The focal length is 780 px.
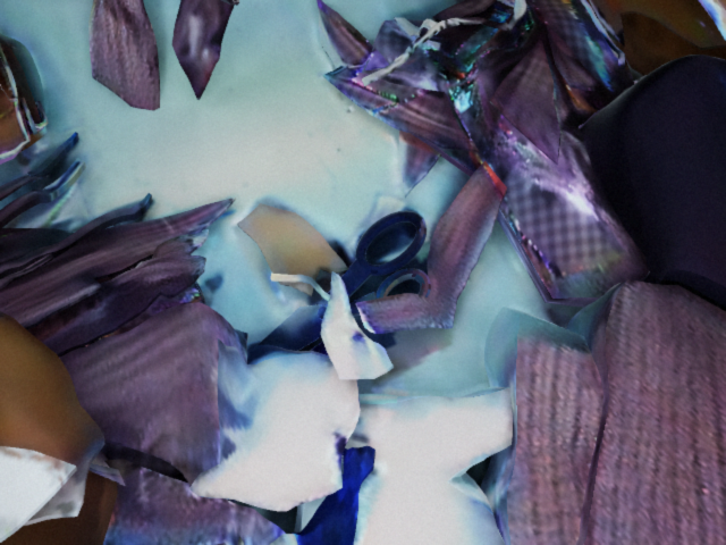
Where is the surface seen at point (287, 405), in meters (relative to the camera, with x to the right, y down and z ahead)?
(-0.060, 0.106, 0.619)

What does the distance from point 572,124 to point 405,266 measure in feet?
0.635

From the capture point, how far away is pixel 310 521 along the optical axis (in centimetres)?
60.8

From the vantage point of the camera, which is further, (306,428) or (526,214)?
(526,214)

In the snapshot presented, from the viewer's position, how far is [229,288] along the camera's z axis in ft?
2.224

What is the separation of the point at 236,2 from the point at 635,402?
456 millimetres

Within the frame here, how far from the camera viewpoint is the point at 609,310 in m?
0.642

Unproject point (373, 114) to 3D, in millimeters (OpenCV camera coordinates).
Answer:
(10, -144, 710)

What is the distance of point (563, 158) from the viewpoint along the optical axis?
26.52 inches

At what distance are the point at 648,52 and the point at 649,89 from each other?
0.414ft

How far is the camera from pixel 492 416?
63.1cm

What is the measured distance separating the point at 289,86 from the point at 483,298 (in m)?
0.265

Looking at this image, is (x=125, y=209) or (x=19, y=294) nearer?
(x=19, y=294)

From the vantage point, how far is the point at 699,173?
1.994ft

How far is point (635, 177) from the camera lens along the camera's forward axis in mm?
632

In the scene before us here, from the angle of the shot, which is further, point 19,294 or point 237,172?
point 237,172

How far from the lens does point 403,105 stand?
28.02 inches

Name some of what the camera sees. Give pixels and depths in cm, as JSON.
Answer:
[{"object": "purple strip", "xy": [133, 47], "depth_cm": 70.9}, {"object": "pointed purple fabric", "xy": [117, 245], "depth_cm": 63.7}, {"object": "tan scrap", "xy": [289, 253], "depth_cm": 67.8}, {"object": "dark navy scissors", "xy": [356, 279], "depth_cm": 67.6}, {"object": "deep blue scrap", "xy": [360, 464], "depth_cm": 59.9}]
